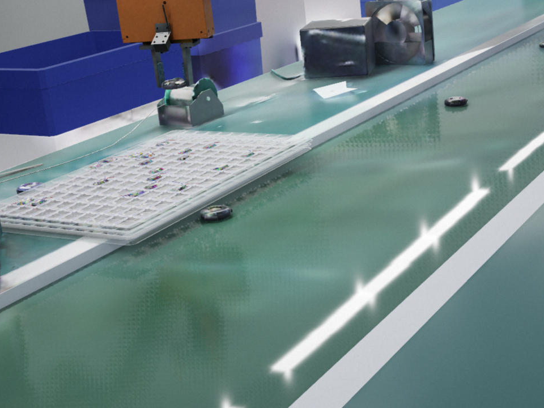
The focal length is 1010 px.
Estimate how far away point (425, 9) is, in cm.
235.1
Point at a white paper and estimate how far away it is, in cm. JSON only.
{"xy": [322, 92], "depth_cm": 214.8}
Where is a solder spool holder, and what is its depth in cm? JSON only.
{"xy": [191, 106], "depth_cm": 193.5}
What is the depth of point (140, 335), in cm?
107.9
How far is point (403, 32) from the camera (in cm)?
235.2
